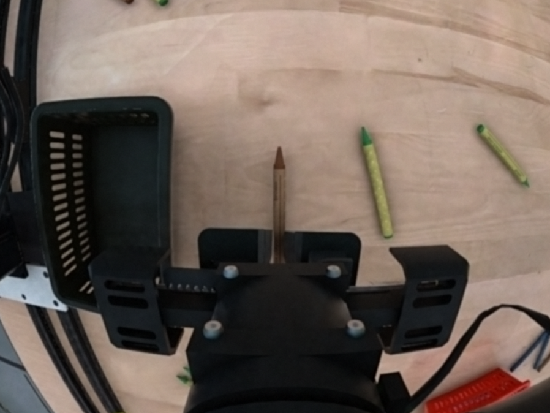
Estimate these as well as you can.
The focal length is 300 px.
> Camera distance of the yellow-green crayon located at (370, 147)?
That's 207 millimeters.
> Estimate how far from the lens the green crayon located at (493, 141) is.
Maybe 202 millimeters.
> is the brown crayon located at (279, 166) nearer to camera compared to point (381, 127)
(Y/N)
Y
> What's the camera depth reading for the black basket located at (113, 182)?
The camera is 221 millimeters from the black basket located at (113, 182).
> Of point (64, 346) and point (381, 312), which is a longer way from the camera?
It's point (64, 346).
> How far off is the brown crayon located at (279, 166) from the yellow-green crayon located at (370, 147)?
I'd say 75 millimeters.
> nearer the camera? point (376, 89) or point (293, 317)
Point (293, 317) is nearer the lens.
